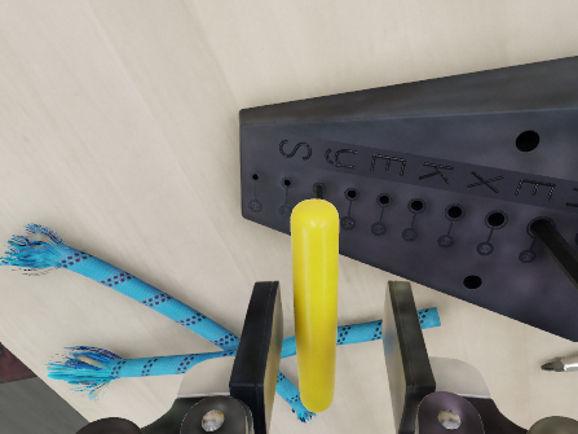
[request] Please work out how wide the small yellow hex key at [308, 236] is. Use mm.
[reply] 12
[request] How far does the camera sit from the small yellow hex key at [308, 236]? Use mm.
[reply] 94
